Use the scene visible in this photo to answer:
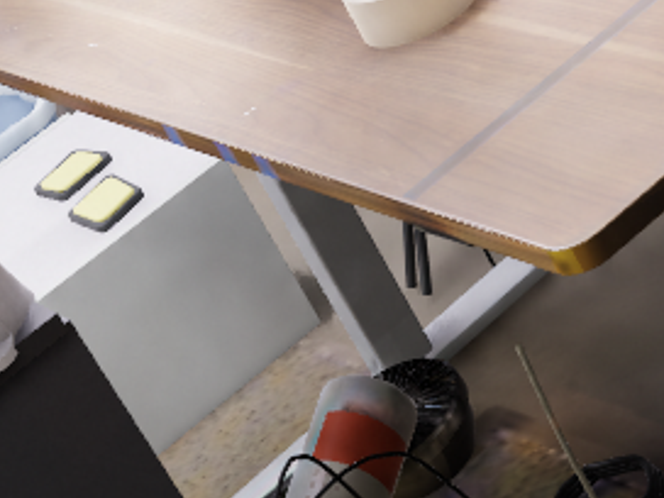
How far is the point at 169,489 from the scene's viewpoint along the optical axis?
2.39 m

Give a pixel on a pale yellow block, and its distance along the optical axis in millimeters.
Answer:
(69,176), 3985 millimeters

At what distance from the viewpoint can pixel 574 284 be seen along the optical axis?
3745 mm

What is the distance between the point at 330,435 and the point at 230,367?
23.39 inches

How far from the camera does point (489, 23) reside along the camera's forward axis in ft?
7.87

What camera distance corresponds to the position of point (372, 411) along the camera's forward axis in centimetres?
336.5

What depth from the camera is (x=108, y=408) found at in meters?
2.34

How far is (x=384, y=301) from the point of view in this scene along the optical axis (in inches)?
144.02

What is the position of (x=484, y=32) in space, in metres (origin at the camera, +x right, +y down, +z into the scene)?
(0.131, -0.186, 2.387)

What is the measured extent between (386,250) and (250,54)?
151.0 centimetres

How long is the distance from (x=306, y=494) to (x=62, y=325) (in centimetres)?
106.1

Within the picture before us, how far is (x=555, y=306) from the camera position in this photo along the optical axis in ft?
12.21

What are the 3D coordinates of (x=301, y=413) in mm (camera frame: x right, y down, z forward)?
(-41, 225, 3805)

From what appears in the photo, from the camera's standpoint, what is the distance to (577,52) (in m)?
2.27
